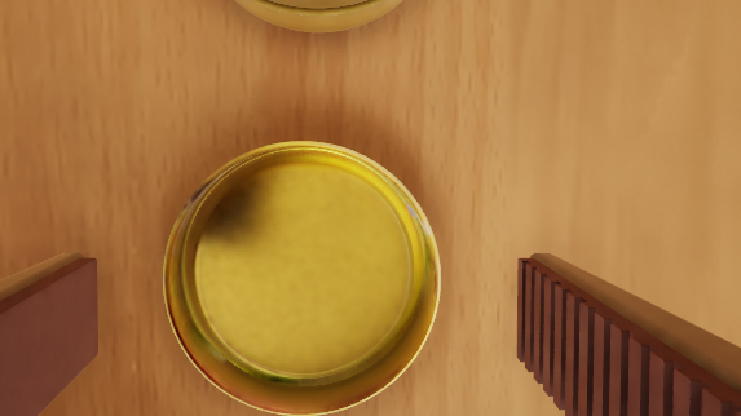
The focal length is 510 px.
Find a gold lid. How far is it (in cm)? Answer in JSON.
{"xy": [287, 309], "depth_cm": 13.0}
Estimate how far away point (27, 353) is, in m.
0.076
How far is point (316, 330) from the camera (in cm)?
13.0
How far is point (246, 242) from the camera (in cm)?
12.9
